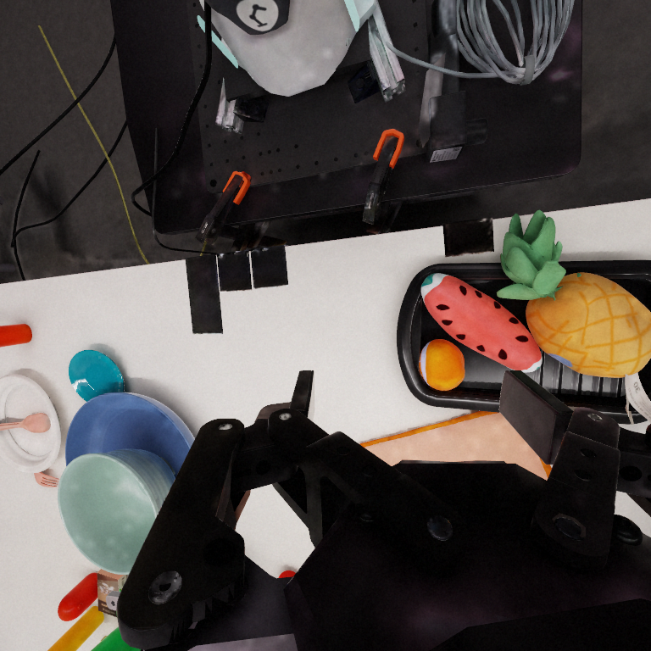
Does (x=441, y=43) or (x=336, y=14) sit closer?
(x=336, y=14)

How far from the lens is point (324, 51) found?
1.150ft

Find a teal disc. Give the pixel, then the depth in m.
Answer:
(89, 379), 0.524 m

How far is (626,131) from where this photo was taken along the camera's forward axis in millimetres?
910

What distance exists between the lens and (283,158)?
43.6 centimetres

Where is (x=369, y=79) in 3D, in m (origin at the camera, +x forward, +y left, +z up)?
(0.374, -0.050, 0.281)

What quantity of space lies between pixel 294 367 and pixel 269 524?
9.36 inches

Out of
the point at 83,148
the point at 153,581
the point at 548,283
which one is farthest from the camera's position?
the point at 83,148

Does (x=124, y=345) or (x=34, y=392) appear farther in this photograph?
(x=34, y=392)

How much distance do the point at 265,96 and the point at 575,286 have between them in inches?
16.68

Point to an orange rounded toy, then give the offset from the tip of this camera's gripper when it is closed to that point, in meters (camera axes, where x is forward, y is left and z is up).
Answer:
[439, 372], offset (0.168, -0.076, -0.024)

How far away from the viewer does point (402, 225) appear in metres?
1.103

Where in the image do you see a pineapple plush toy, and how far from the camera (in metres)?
(594, 333), 0.266 metres

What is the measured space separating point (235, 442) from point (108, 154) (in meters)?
1.730

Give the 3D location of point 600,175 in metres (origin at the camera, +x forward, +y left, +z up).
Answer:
(0.939, -0.786, 0.427)

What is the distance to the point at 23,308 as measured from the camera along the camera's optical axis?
1.829ft

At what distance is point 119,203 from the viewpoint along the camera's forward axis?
55.49 inches

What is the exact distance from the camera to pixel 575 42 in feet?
1.133

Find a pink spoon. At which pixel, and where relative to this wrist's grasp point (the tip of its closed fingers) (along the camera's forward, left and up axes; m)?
(37, 425), offset (0.398, 0.532, -0.148)

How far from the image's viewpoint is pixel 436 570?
5.9 centimetres

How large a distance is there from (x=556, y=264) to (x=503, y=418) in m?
0.177

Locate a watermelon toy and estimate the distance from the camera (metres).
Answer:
(489, 332), 0.320 metres
